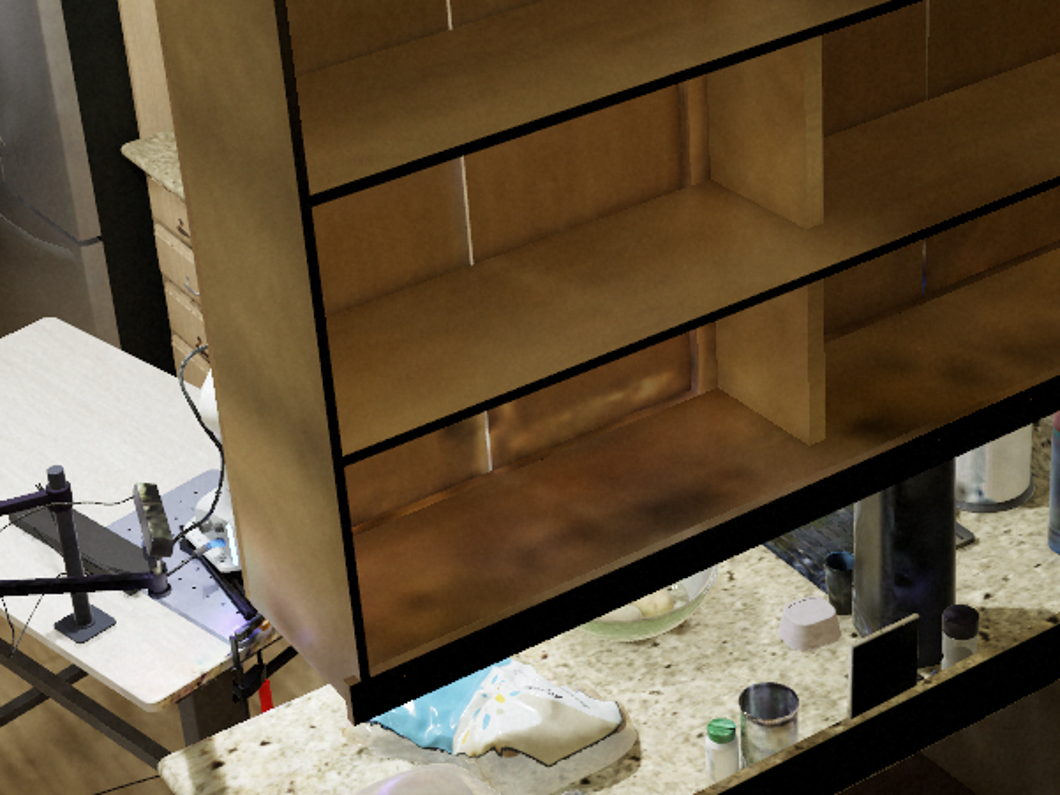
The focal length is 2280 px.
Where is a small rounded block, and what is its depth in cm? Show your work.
Pixel: (799, 619)
Opposite edges: (777, 634), (835, 615)
Span in the image = √((835 - 777)² + (634 - 615)²) = 61 px
Physical span ≈ 9.6 cm
Distance from the camera = focal length · physical span / span in the image = 2280 · 9.6 / 61 = 358.8 cm
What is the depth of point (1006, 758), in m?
4.194
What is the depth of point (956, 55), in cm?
322.1
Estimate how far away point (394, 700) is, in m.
2.688
